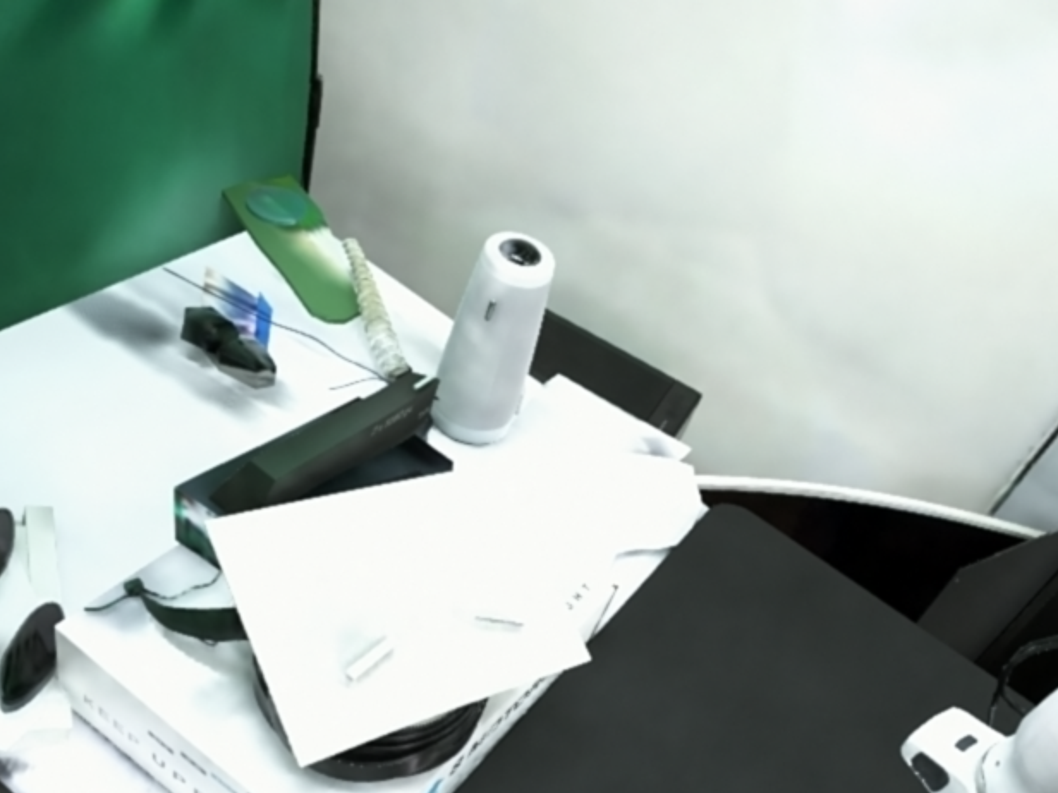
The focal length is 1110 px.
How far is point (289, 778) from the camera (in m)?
0.923
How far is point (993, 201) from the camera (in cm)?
180.2
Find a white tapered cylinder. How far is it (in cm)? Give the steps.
Pixel: (500, 306)
Endpoints: (451, 325), (533, 352)
Span in pixels = √((533 - 451)² + (352 - 325)²) = 86 px
Actual span ≈ 10.1 cm
Depth = focal length · actual span / span in pixels = 1110 · 10.1 / 86 = 130.4 cm
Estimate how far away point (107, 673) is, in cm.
93.9
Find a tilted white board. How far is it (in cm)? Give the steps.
Pixel: (342, 605)
Endpoints: (359, 489), (442, 713)
Span in pixels = √((442 - 359)² + (713 - 489)²) = 239 px
Actual span ≈ 21.3 cm
Depth = focal length · actual span / span in pixels = 1110 · 21.3 / 239 = 98.9 cm
